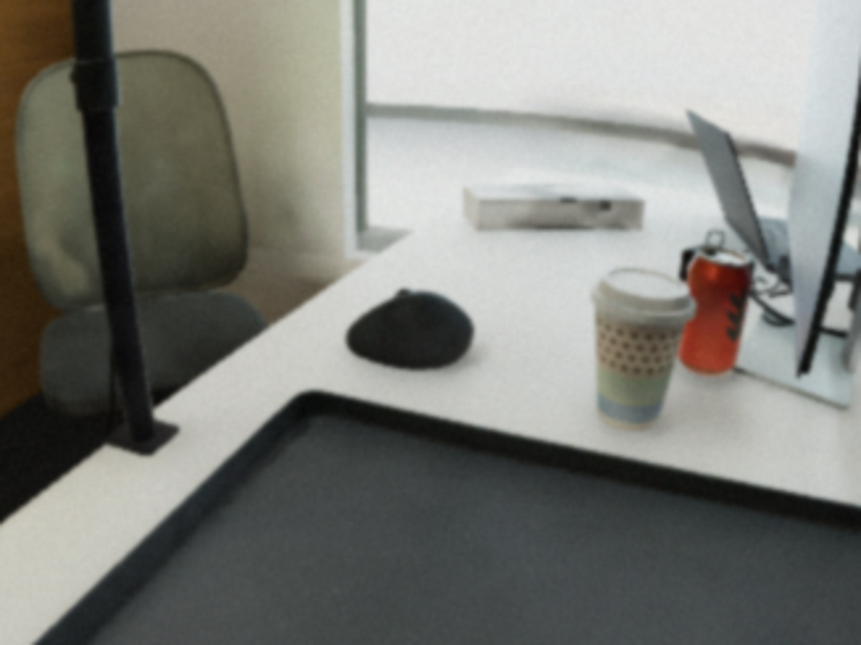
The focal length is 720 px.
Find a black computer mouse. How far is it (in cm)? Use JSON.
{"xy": [398, 330], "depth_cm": 69.3}
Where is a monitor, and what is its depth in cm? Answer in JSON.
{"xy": [775, 364], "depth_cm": 70.3}
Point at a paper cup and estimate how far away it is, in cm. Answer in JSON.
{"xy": [630, 404], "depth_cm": 58.7}
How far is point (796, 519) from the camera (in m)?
0.479
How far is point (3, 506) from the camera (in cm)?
167.5
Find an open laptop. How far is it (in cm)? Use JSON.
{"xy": [772, 243], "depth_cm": 110.1}
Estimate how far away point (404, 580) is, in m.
0.441
